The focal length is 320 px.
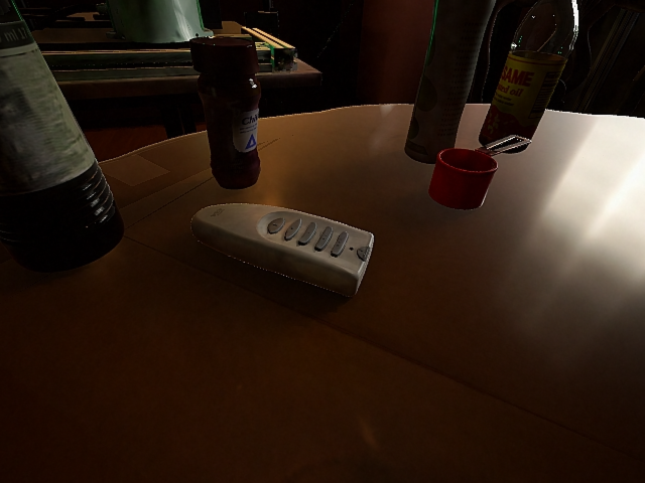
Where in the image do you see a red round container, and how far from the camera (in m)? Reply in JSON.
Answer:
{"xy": [454, 179], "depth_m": 0.270}

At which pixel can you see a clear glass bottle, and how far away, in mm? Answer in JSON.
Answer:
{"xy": [527, 71], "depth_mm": 331}

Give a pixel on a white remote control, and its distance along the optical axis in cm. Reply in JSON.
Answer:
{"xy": [292, 236], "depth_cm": 21.0}

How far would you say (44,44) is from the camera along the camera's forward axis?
20.81 inches

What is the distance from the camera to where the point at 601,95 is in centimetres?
118.0

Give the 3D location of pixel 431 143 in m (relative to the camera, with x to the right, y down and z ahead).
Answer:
(0.115, -0.104, 0.340)

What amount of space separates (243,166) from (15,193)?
0.496ft

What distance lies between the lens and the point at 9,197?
17.2 cm

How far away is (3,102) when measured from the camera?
0.154 metres

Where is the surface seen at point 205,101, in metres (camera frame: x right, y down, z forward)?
(-0.091, -0.109, 0.249)

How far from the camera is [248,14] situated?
0.875 metres

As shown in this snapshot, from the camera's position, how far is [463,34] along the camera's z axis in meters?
0.280

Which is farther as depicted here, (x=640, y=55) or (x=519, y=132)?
(x=640, y=55)

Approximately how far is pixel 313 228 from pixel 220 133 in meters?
0.120

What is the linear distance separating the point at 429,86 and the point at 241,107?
7.26 inches

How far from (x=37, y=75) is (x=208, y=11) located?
1294 mm

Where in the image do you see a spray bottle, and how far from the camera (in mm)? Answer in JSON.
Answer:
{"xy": [454, 68], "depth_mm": 296}

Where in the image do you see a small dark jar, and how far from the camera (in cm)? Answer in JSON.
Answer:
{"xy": [233, 111], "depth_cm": 25.1}

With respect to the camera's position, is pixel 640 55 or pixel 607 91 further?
pixel 607 91

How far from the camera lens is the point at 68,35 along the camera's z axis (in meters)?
0.601

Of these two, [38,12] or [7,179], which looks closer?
[7,179]

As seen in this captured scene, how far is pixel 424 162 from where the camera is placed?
35.6cm
